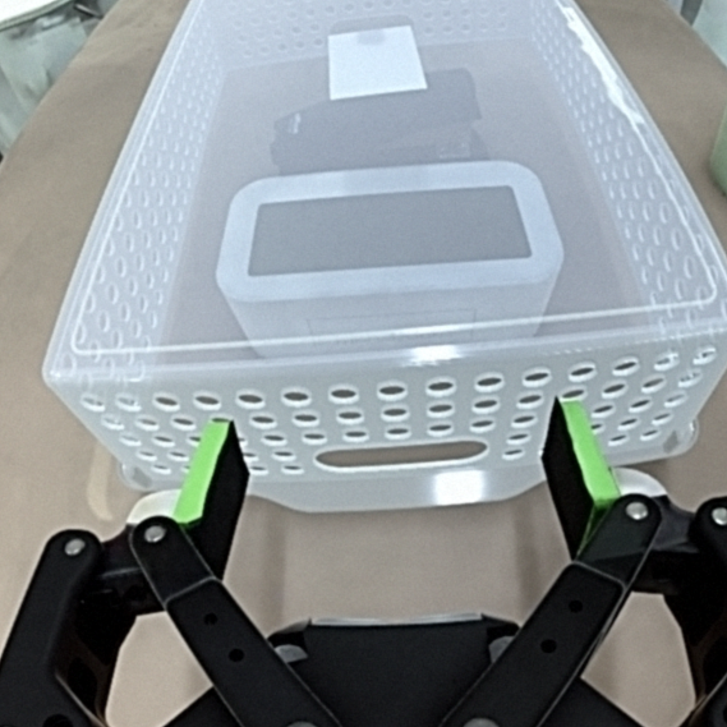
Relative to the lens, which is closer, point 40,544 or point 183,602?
point 183,602

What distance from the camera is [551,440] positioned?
139 mm

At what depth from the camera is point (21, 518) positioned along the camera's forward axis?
21.2cm

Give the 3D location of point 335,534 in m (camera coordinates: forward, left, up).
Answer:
(0.203, 0.010, -0.066)

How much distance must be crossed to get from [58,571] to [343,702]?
6.4 cm

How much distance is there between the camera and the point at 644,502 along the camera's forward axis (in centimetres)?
10.1

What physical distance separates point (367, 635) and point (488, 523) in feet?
0.402

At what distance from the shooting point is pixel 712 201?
0.867 ft

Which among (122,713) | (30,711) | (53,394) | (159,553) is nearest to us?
(30,711)

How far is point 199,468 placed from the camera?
0.128 meters

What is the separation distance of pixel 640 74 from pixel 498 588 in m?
0.360

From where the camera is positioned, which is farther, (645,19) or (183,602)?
(645,19)

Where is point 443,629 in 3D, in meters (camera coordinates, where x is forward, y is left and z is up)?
(0.087, -0.014, -0.046)

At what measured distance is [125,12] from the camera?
0.470 meters

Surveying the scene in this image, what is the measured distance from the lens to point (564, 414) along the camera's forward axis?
13.0cm

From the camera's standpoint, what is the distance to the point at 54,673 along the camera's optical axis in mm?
77

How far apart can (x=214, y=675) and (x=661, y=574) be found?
0.090 metres
